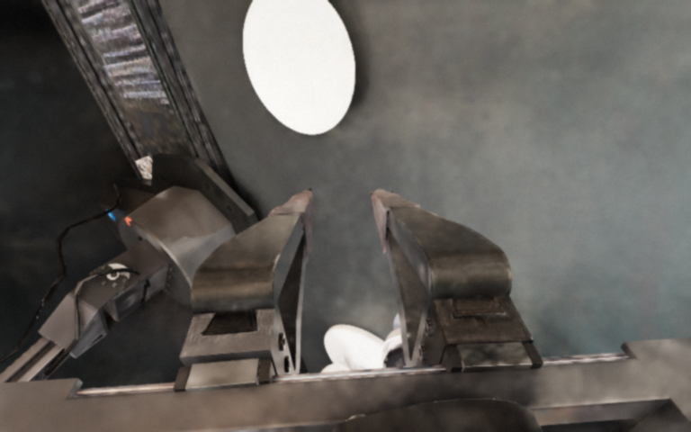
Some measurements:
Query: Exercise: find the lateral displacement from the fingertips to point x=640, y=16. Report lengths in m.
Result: right by 0.131 m
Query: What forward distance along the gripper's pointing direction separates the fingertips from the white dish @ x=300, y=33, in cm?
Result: 13.0 cm
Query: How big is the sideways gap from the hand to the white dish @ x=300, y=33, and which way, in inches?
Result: left by 0.9 in
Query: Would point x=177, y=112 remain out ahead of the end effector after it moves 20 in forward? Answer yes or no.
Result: no
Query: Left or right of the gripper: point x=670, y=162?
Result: right
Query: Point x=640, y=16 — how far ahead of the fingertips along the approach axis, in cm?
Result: 3.0 cm
